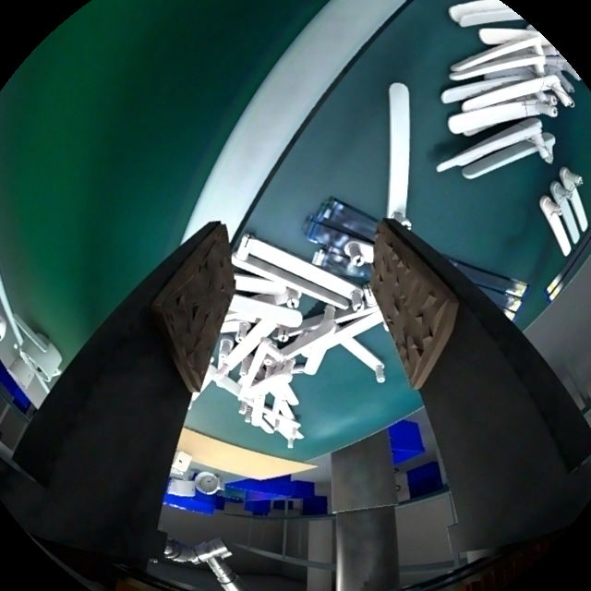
The range from the camera to the tan sheet @ x=260, y=469 is 588 mm.
The depth of the white stick @ x=489, y=98 is 92 mm.
The estimated depth of the spot at pixel x=121, y=166 from the camera is 153 mm.
